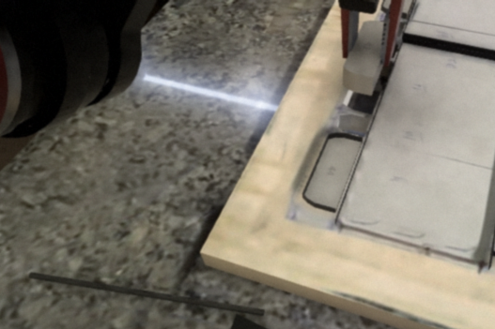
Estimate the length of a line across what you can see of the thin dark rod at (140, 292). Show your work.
Physical size ≈ 15.9 cm
Edges: (29, 275), (263, 312)
Size in pixels = √((263 − 29)² + (312 − 275)²) = 237 px
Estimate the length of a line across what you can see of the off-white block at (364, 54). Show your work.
Physical size ≈ 2.5 cm
Edges: (352, 50), (381, 61)
Size in pixels = √((381 − 352)² + (61 − 50)²) = 31 px
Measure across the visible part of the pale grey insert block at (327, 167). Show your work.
Physical size ≈ 2.7 cm
Edges: (315, 163), (349, 176)
Size in pixels = √((349 − 315)² + (176 − 163)²) = 36 px
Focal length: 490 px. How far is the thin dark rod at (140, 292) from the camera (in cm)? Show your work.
Depth = focal length × physical size / size in pixels = 490 × 15.9 / 237 = 32.9 cm
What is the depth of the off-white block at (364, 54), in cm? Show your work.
Depth = focal length × physical size / size in pixels = 490 × 2.5 / 31 = 39.5 cm
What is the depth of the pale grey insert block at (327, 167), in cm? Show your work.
Depth = focal length × physical size / size in pixels = 490 × 2.7 / 36 = 36.8 cm
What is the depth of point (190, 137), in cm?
40.0
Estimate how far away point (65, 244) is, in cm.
34.4
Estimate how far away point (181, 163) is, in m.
0.385
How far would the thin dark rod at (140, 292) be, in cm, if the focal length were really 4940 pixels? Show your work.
Depth = focal length × physical size / size in pixels = 4940 × 15.9 / 237 = 331.4 cm
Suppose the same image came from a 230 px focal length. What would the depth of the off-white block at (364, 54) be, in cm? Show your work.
Depth = focal length × physical size / size in pixels = 230 × 2.5 / 31 = 18.5 cm
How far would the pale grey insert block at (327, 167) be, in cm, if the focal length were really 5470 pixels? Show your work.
Depth = focal length × physical size / size in pixels = 5470 × 2.7 / 36 = 410.3 cm
